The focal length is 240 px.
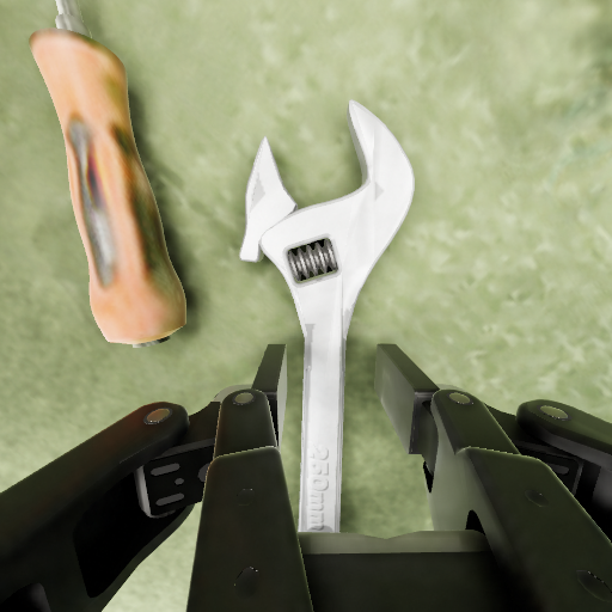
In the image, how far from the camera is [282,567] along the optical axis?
0.03 metres

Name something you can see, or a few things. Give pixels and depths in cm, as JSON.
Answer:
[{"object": "silver adjustable wrench", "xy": [362, 232], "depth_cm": 9.8}, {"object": "orange screwdriver", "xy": [118, 222], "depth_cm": 8.4}]

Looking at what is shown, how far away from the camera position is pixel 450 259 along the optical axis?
11.4cm

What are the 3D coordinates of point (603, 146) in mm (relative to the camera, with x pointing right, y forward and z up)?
(128, 105, 69)

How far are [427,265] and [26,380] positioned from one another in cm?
20.9

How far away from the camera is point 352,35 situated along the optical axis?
9.6 centimetres

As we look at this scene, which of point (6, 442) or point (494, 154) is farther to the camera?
point (6, 442)

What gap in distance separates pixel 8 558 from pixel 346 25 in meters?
0.17

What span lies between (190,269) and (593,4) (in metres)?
0.20

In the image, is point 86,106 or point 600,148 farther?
point 600,148

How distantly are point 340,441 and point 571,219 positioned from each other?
0.15 m

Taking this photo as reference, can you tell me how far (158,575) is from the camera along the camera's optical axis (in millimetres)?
152

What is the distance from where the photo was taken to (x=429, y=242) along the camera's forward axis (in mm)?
112

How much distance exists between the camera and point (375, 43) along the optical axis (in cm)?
9.7

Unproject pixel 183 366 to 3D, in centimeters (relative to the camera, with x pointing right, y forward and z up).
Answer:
(-6.2, 12.4, -3.1)

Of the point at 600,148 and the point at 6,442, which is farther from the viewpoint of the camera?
the point at 6,442

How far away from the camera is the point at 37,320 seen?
0.12 meters

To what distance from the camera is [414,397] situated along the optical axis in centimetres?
7.0
